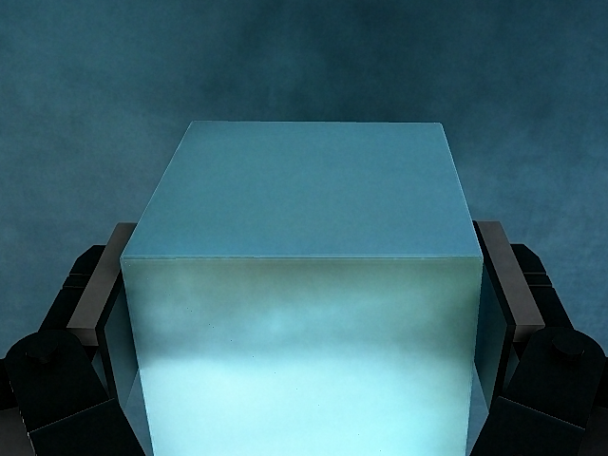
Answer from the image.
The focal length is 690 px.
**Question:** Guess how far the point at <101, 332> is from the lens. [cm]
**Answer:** 11.9 cm

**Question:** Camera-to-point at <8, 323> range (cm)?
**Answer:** 33.5 cm

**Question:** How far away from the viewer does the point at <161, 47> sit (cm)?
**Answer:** 26.3 cm

